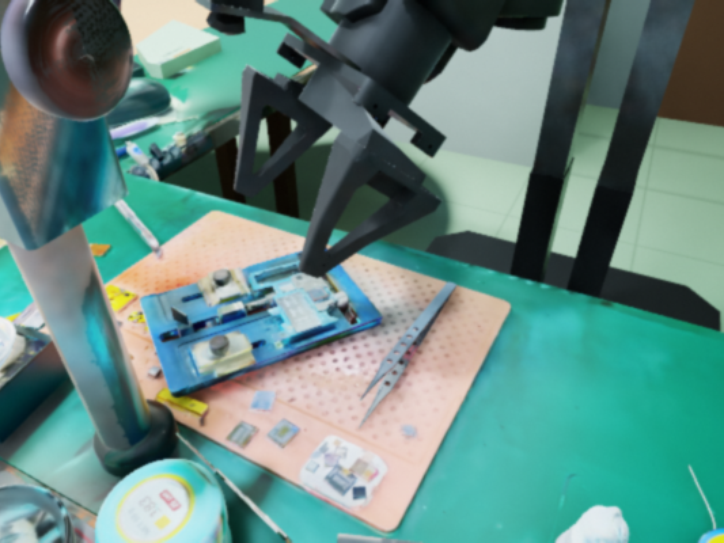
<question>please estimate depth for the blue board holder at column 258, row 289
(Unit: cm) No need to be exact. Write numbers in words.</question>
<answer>Thirty-five centimetres.</answer>
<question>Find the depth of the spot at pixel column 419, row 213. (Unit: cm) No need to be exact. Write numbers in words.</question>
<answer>Twenty-nine centimetres.</answer>
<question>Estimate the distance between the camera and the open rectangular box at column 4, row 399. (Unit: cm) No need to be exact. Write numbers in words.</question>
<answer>Twenty-eight centimetres.</answer>
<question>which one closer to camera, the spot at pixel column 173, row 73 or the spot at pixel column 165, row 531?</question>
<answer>The spot at pixel column 165, row 531.</answer>
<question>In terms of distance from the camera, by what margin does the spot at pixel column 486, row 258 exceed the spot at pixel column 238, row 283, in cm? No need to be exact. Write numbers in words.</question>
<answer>Eighty-eight centimetres.</answer>
